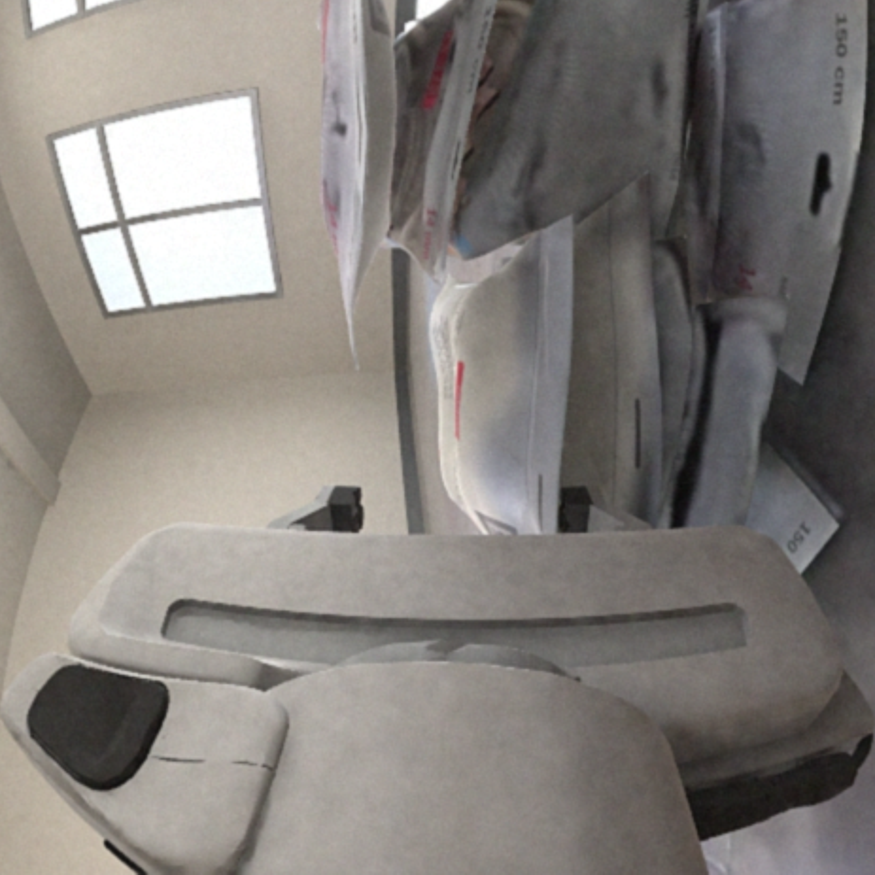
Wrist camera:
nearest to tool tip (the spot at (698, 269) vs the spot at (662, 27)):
The spot at (698, 269).
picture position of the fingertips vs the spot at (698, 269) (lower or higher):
Lower.
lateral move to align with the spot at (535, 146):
Right by 3.3 centimeters.
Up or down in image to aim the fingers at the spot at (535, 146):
Up.
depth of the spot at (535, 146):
20.1 centimeters.
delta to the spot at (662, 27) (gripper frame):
Right by 8.6 centimeters; up by 20.1 centimeters; forward by 3.4 centimeters.
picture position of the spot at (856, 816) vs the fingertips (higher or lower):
Lower.
